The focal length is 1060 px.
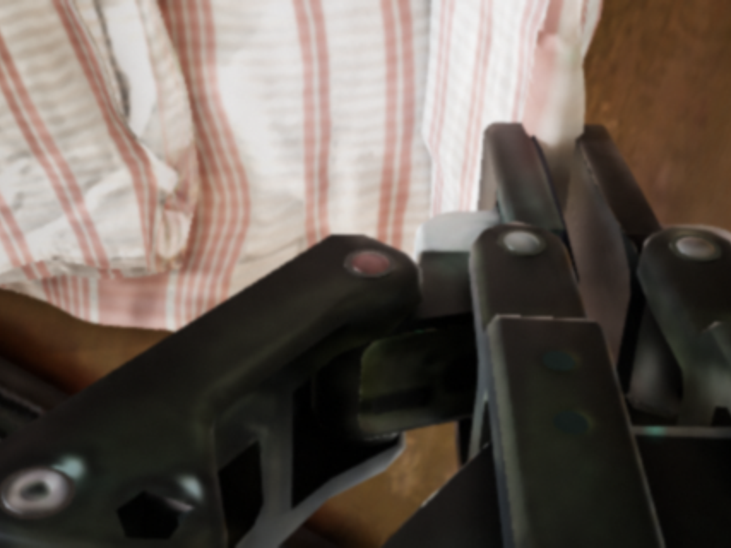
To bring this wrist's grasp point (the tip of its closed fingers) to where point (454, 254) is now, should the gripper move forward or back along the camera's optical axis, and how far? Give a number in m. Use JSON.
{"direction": "back", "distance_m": 0.037}

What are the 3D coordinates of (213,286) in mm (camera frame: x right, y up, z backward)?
(-58, -5, -403)

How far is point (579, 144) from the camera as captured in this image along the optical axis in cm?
15.7

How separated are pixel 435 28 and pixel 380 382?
240 millimetres

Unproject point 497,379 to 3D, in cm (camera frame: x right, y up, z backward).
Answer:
(1.2, -1.0, -9.7)

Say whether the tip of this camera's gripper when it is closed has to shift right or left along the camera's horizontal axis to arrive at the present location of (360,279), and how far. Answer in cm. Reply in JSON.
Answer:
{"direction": "left", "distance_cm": 2.9}

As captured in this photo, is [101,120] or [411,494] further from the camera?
[411,494]

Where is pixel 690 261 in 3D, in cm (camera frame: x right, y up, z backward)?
(3.8, 0.2, -12.3)

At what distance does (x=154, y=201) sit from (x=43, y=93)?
0.176ft

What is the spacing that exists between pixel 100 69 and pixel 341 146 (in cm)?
8.6

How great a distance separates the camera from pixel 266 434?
0.106m

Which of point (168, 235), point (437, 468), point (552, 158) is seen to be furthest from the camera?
point (437, 468)

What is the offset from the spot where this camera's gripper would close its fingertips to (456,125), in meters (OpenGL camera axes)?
(0.001, 0.032, -0.164)

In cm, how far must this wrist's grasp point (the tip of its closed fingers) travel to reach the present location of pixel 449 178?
17.9

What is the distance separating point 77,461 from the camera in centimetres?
9.0

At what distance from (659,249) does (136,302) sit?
311 mm

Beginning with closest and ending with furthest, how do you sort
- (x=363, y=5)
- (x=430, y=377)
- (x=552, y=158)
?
1. (x=430, y=377)
2. (x=552, y=158)
3. (x=363, y=5)

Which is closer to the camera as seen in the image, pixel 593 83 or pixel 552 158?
pixel 552 158

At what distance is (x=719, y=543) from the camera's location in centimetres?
8.7

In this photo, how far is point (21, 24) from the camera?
350mm

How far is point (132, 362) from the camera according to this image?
0.101m

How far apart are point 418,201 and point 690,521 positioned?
0.969 feet

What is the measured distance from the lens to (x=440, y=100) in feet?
1.130

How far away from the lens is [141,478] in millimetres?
88

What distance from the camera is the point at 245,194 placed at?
0.383 metres

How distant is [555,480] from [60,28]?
308 mm

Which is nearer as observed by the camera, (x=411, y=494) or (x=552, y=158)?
(x=552, y=158)
